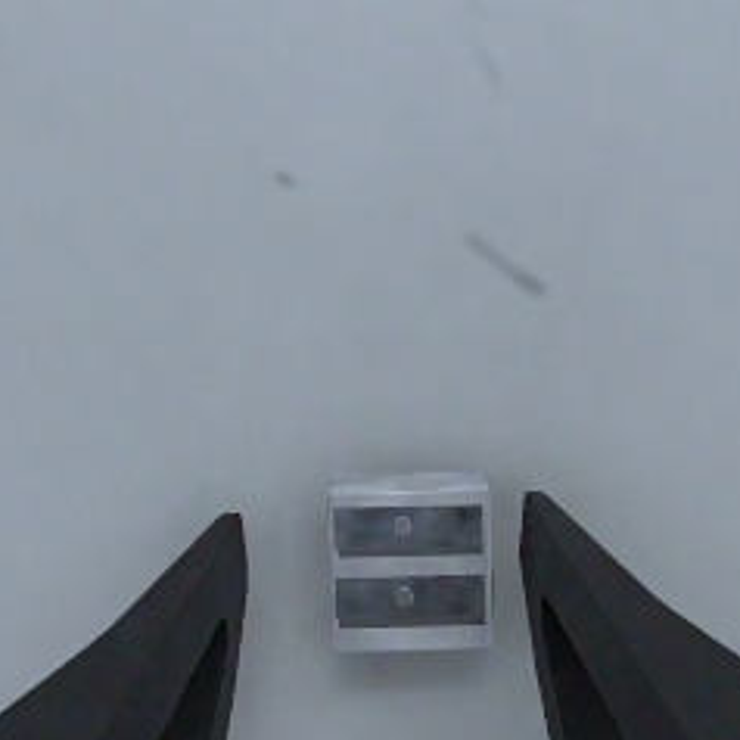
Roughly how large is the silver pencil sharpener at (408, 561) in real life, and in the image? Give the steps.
Real size ≈ 2.5 cm
Edges: (329, 563), (490, 559)
Size in the image = sqrt((490 - 329)^2 + (563 - 559)^2) = 161 px
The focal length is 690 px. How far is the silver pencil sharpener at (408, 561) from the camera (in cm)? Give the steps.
Distance from the camera = focal length * real size / size in the image = 690 * 2.5 / 161 = 10.7 cm
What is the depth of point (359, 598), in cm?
10.6
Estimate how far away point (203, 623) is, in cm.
8.7
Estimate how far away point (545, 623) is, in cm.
9.6
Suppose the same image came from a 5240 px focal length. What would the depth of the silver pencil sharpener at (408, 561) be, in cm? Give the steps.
Distance from the camera = focal length * real size / size in the image = 5240 * 2.5 / 161 = 81.4 cm
